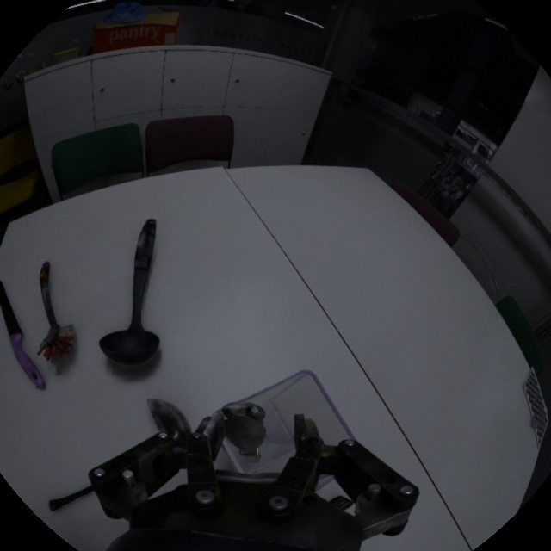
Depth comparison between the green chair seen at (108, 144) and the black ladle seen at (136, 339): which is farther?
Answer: The green chair
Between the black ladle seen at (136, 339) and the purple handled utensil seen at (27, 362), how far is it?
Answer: About 22.5 cm
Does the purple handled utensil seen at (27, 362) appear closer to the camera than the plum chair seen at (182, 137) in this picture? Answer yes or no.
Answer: Yes
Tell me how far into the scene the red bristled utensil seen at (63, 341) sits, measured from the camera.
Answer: About 24.5 cm
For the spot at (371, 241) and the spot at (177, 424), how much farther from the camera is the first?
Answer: About 42.5 cm
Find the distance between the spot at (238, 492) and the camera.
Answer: About 6.3 cm
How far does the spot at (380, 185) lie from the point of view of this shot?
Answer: About 94.1 cm
